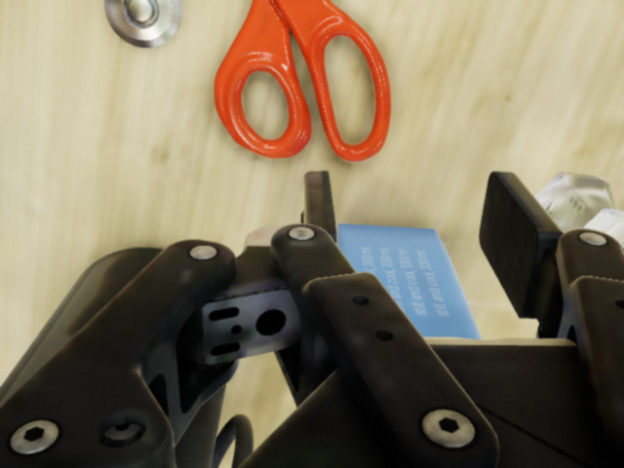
(1) How far away does the scissors at pixel (254,41) sit from the point where this was shot? [m]
Solution: Approx. 0.271 metres
(2) How far away does the surface at (83,260) sit from the point where this was shot? [m]
Solution: Approx. 0.324 metres
(3) How far away does the surface at (112,466) sit from the point where this was shot? [m]
Solution: Approx. 0.073 metres
(4) How far away does the surface at (516,152) sit from the point where this was shot? [m]
Solution: Approx. 0.300 metres
(5) How far away does the surface at (586,245) sit from the point where this was shot? [m]
Solution: Approx. 0.122 metres
(6) How far away does the surface at (52,94) sit from the point where this was shot? [m]
Solution: Approx. 0.289 metres
(7) Say the depth of the surface at (101,408). [m]
Solution: Approx. 0.080 metres
(8) For this image, determine the depth of the surface at (136,321). [m]
Solution: Approx. 0.097 metres
